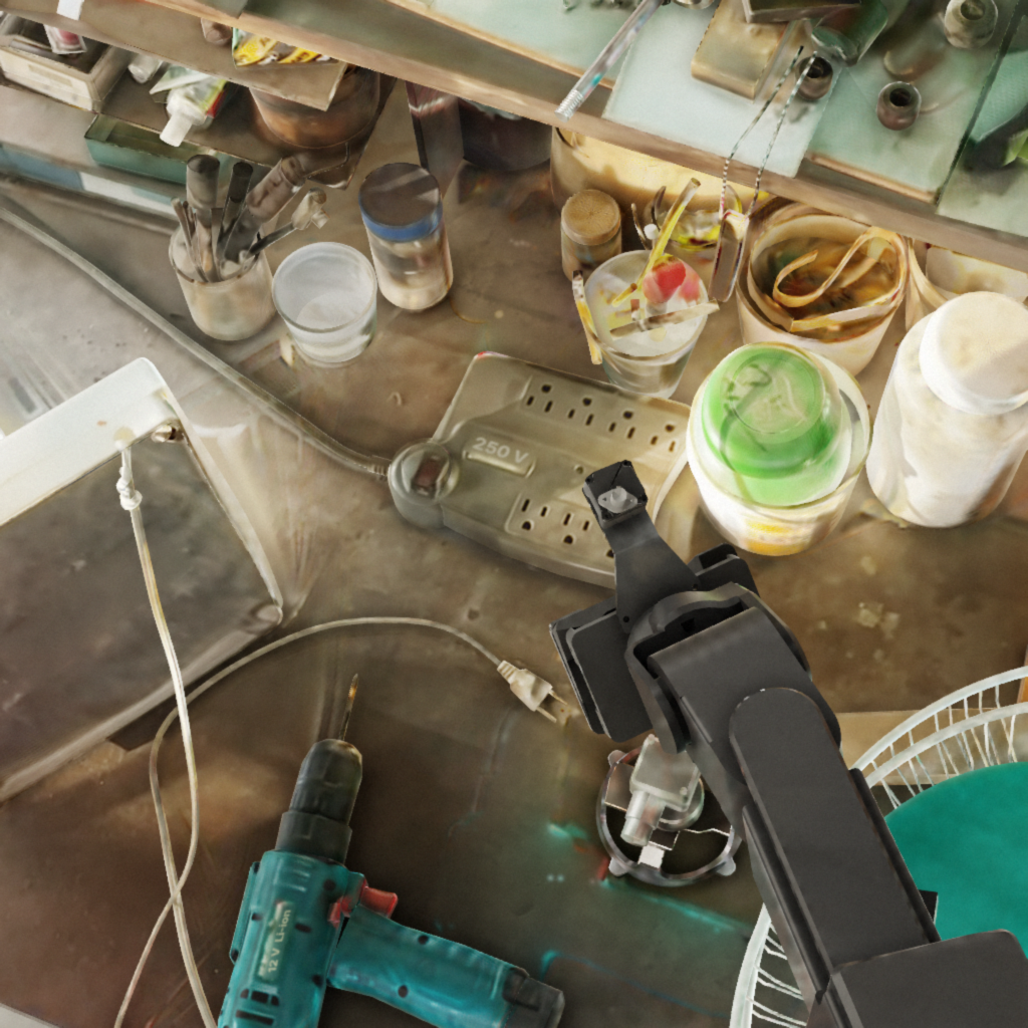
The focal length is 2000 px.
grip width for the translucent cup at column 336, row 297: 6.6 cm
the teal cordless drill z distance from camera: 111.1 cm
